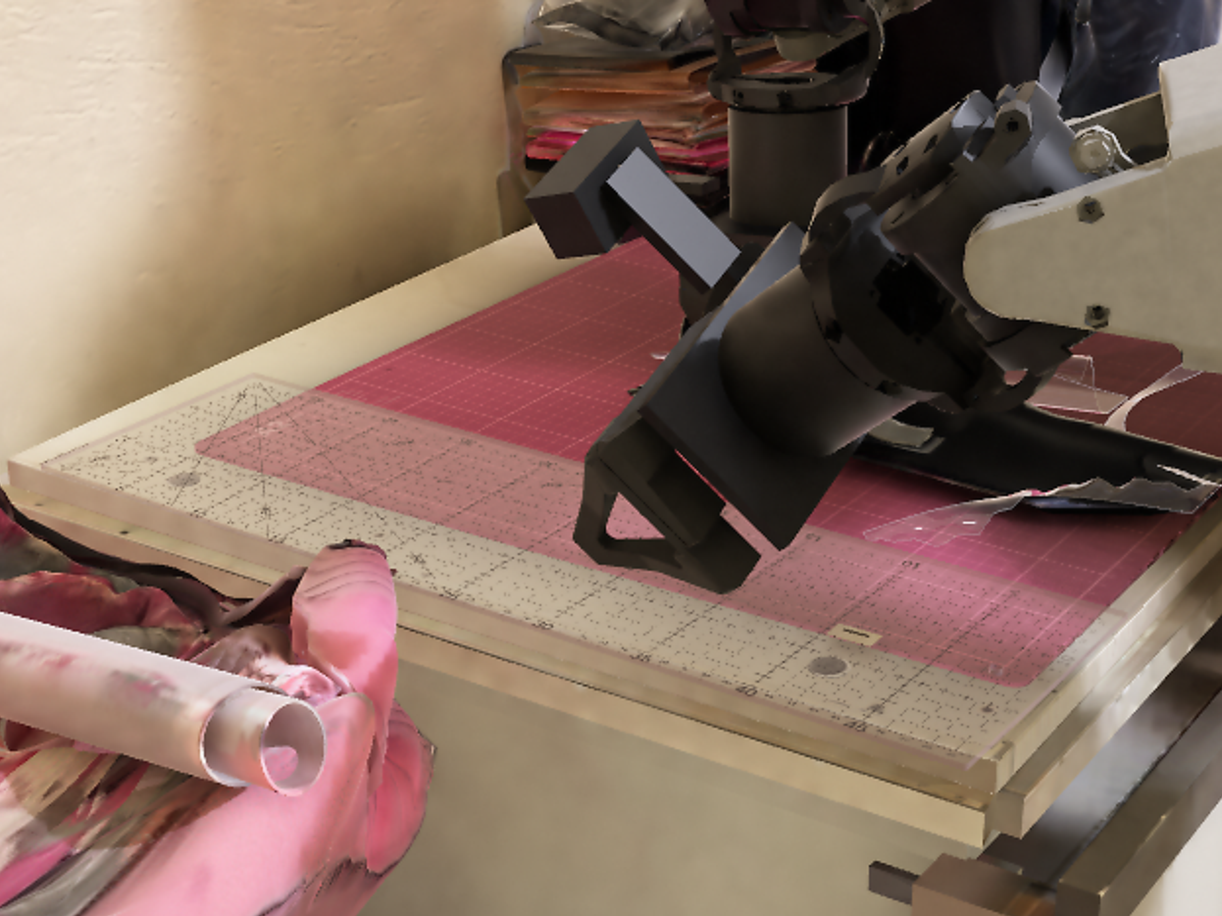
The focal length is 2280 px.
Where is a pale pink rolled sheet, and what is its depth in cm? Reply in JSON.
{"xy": [59, 699], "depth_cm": 82.1}
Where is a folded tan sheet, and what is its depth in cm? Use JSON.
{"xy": [675, 77], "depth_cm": 140.8}
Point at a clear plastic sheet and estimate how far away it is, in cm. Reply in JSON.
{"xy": [952, 522], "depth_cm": 99.2}
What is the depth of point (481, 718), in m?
1.033
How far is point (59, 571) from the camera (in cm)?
101.2
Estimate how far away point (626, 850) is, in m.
1.010
